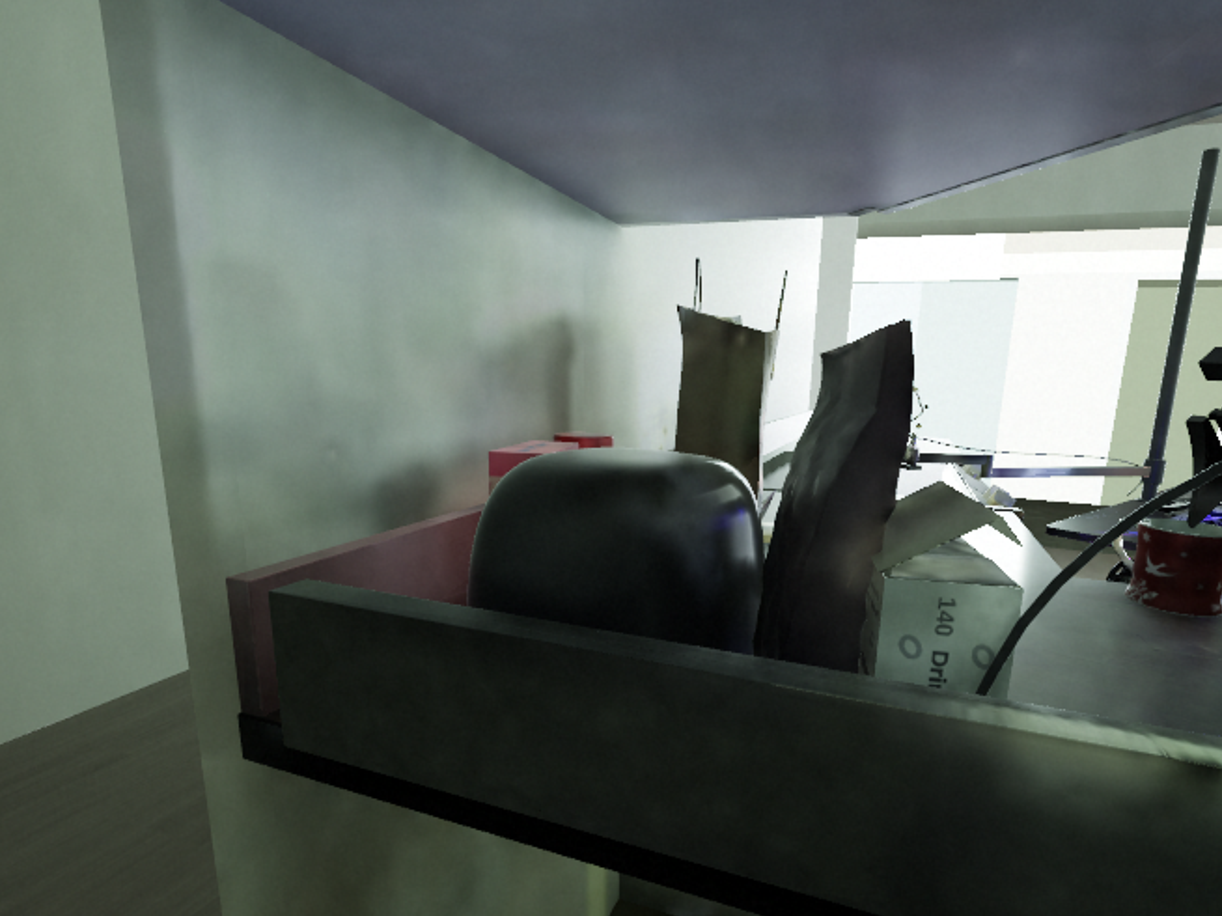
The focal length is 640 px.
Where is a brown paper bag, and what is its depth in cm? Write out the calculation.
Position in the image: (724, 357)
Opposite edges: (681, 380), (768, 389)
Size in pixels = sqrt((768 - 681)**2 + (389 - 380)**2) = 87 px
Physical size ~ 11.4 cm
Depth = focal length * physical size / size in pixels = 640 * 11.4 / 87 = 83.9 cm
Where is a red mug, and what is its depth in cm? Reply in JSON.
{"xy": [1204, 551], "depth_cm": 70.2}
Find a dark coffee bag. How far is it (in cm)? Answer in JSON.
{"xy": [827, 633], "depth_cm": 38.8}
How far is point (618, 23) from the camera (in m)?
0.408
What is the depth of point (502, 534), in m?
0.424
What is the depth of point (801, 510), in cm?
40.6
